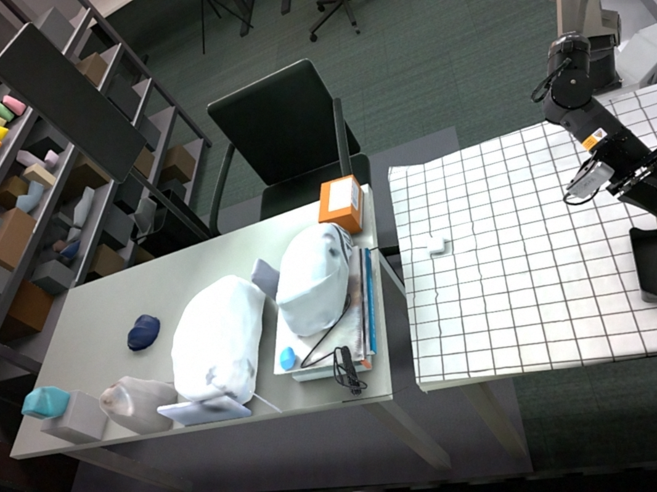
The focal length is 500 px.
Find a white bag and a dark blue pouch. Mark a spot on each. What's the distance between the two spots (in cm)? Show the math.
White bag: at (228, 346), depth: about 111.3 cm
Dark blue pouch: at (147, 335), depth: about 146.3 cm
Gap across the image: about 27.6 cm
Depth gap = 146.3 - 111.3 = 35.0 cm
Distance = sqrt(gap across the image^2 + depth gap^2) = sqrt(27.6^2 + 35.0^2) = 44.6 cm
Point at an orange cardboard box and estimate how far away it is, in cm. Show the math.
Location: (341, 199)
Edges: (319, 203), (363, 204)
Size in the image = sqrt((363 - 319)^2 + (204 - 203)^2) = 44 px
Physical size: about 11.8 cm
Distance = focal length * physical size / size in the image = 500 * 11.8 / 44 = 134.1 cm
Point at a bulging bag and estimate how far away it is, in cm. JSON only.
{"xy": [306, 288], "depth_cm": 103.6}
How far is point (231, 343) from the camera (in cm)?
112.0
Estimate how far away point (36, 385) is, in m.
1.65
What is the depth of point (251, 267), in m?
1.44
